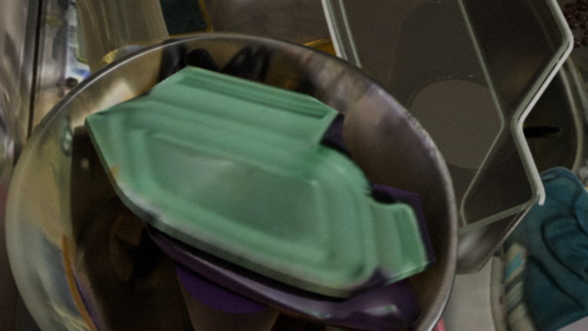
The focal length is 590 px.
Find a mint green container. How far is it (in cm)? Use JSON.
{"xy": [353, 232], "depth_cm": 30.2}
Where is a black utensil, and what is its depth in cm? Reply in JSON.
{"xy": [549, 133], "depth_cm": 45.7}
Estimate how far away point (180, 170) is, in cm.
31.1
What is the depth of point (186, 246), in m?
0.30
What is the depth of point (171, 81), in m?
0.35
